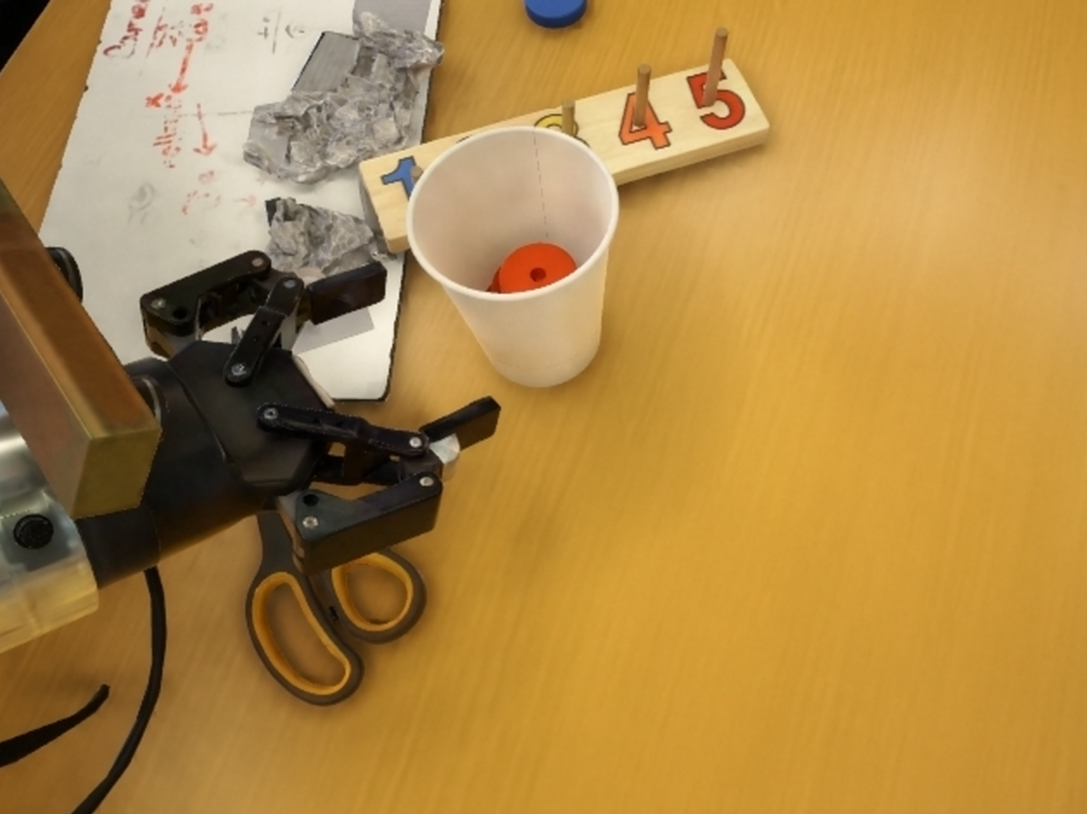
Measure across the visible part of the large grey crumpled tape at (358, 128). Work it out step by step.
Actual size ~ 11.1 cm
Edge pixels: (281, 177), (427, 36)
Apparent size = sqrt((427 - 281)**2 + (177 - 36)**2) = 203 px
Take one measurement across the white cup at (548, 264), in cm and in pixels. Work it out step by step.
Actual size ~ 11.1 cm
Edge pixels: (460, 141), (599, 335)
Apparent size = sqrt((599 - 460)**2 + (335 - 141)**2) = 239 px
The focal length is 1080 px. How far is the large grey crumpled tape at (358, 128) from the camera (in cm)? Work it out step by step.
Depth = focal length * actual size / apparent size = 1080 * 11.1 / 203 = 59.1 cm
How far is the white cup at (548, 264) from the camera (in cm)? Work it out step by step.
Depth = focal length * actual size / apparent size = 1080 * 11.1 / 239 = 50.2 cm
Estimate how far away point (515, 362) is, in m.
0.51
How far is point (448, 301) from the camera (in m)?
0.56
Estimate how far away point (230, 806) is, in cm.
46.2
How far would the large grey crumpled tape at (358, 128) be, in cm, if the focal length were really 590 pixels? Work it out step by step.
Depth = focal length * actual size / apparent size = 590 * 11.1 / 203 = 32.3 cm
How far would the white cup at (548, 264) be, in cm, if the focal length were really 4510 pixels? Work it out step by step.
Depth = focal length * actual size / apparent size = 4510 * 11.1 / 239 = 209.5 cm
